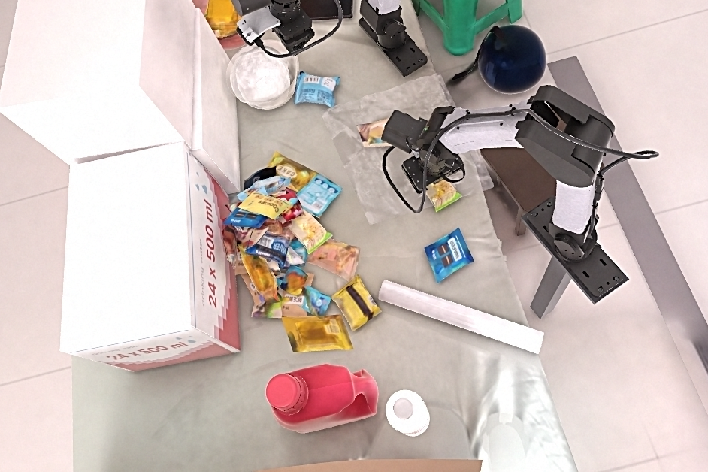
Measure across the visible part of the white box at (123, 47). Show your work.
True span ≈ 32.9 cm
Edges: (9, 44), (194, 50)
Span in the image = √((194 - 9)² + (50 - 44)²) = 185 px
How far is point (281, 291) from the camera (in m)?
1.24
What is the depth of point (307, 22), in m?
1.20
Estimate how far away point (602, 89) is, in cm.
191.7
